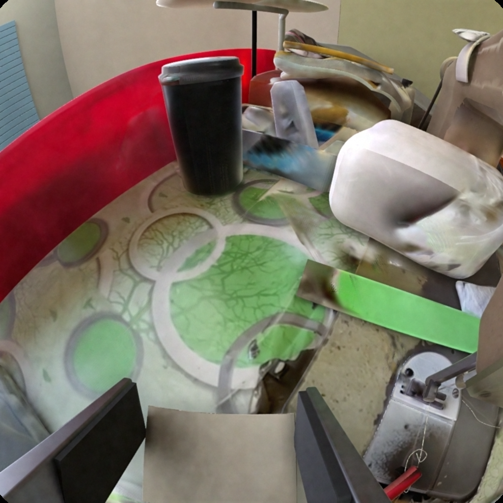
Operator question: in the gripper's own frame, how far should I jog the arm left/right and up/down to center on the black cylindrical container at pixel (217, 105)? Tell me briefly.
Go 1.4 centimeters left and 19.2 centimeters up.
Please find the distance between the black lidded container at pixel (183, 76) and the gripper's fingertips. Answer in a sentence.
The gap from the gripper tips to the black lidded container at pixel (183, 76) is around 21.6 centimeters.
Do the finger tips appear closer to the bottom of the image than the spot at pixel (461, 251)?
Yes.
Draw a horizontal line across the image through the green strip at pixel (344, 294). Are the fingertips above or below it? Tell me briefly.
In the image, the fingertips are below the green strip at pixel (344, 294).
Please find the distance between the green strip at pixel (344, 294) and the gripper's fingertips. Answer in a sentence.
The gap from the gripper tips to the green strip at pixel (344, 294) is around 12.3 centimeters.
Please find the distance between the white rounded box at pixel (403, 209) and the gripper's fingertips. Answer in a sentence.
The gap from the gripper tips to the white rounded box at pixel (403, 209) is around 18.1 centimeters.
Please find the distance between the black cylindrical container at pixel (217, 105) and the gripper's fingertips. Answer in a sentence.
The gap from the gripper tips to the black cylindrical container at pixel (217, 105) is around 21.2 centimeters.
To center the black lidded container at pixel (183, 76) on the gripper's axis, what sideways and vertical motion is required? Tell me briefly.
Move the gripper 3.9 centimeters left and 20.4 centimeters up.
